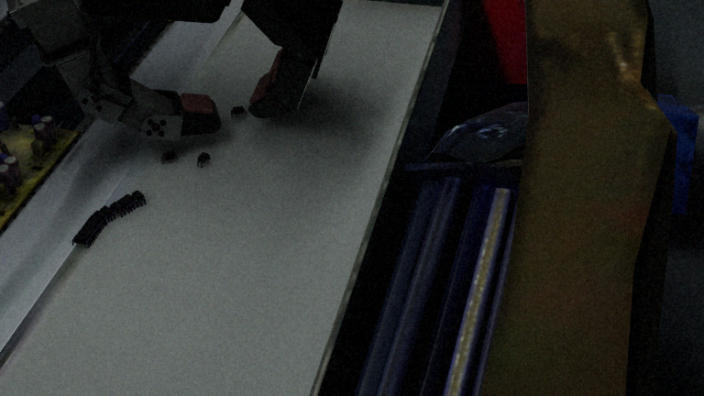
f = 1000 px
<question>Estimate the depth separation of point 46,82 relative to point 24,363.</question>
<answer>Relative to the camera, point 46,82 is deeper than point 24,363 by 50.1 centimeters.</answer>
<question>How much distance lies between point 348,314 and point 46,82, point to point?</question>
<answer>Measured in 3D, the distance from point 348,314 to point 46,82 is 64.6 centimeters.</answer>
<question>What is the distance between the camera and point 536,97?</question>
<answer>The distance from the camera to point 536,97 is 38.5 centimeters.</answer>
